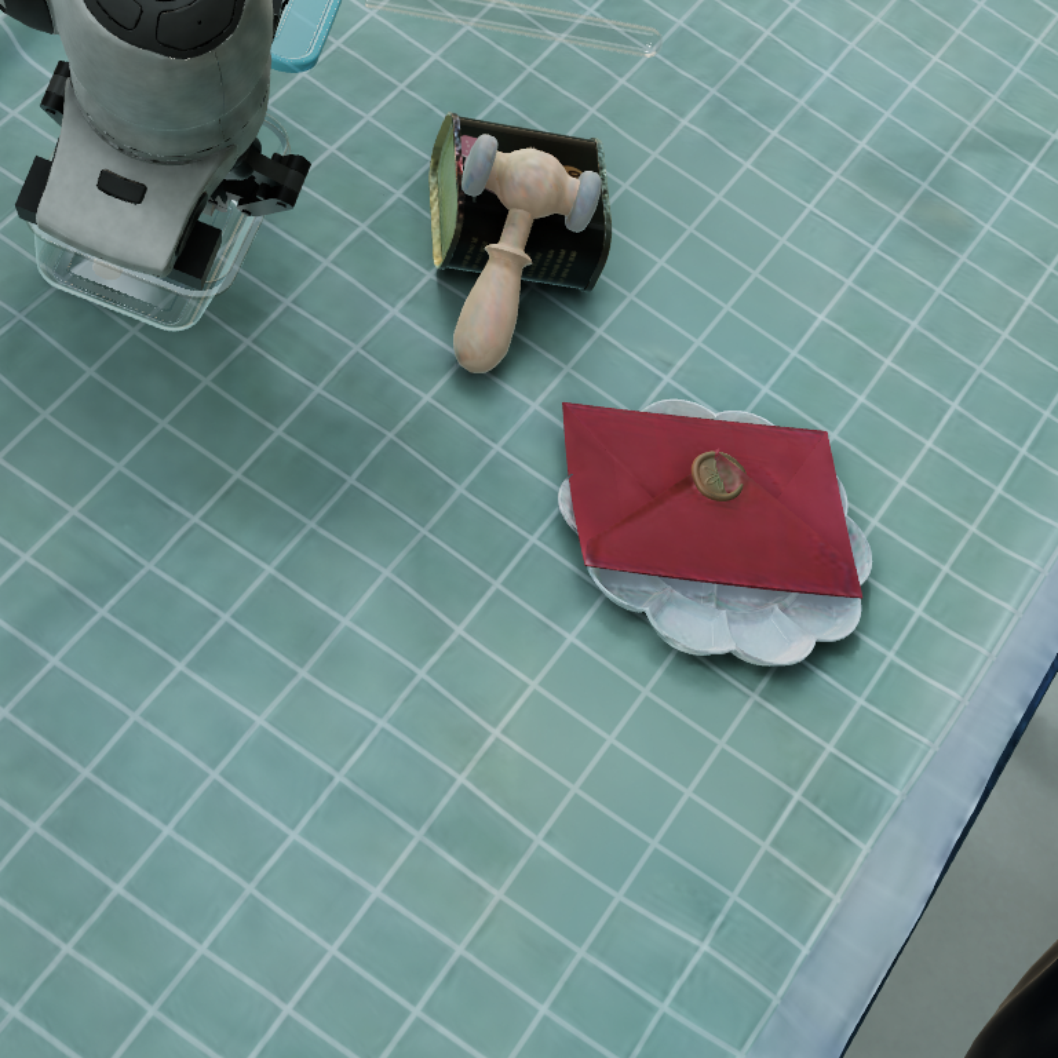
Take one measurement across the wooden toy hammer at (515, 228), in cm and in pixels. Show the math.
True size: about 13.0 cm
Opposite edges: (468, 371), (542, 151)
Size in pixels = sqrt((542 - 468)^2 + (371 - 151)^2) = 232 px
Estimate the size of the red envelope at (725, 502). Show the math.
True size: about 16.1 cm
Opposite edges: (569, 485), (844, 515)
Size in pixels = sqrt((844 - 569)^2 + (515 - 485)^2) = 277 px
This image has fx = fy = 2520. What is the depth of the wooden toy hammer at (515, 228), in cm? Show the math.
Distance = focal length * true size / size in pixels = 2520 * 13.0 / 232 = 141.2 cm
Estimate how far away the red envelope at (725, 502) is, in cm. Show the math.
Distance = focal length * true size / size in pixels = 2520 * 16.1 / 277 = 146.5 cm
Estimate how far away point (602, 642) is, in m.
1.335
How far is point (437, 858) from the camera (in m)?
1.227
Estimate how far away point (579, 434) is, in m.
1.394
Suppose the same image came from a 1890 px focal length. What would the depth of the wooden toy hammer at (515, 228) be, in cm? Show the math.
Distance = focal length * true size / size in pixels = 1890 * 13.0 / 232 = 105.9 cm
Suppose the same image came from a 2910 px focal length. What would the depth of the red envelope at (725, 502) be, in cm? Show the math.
Distance = focal length * true size / size in pixels = 2910 * 16.1 / 277 = 169.1 cm
